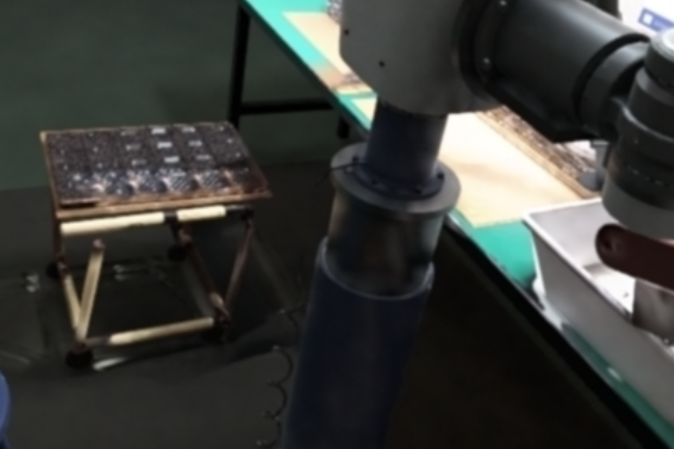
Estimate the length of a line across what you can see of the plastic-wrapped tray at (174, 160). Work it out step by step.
True size: about 48.1 cm
Opposite edges: (51, 172), (250, 154)
Apparent size = sqrt((250 - 51)^2 + (172 - 154)^2) = 200 px
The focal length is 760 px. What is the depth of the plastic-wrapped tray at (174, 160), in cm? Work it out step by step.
Distance = focal length * true size / apparent size = 760 * 48.1 / 200 = 182.8 cm
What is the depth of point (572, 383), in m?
2.124
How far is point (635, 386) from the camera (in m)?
1.057
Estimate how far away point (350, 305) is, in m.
1.096
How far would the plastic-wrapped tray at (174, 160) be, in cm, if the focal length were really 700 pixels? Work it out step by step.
Distance = focal length * true size / apparent size = 700 * 48.1 / 200 = 168.3 cm
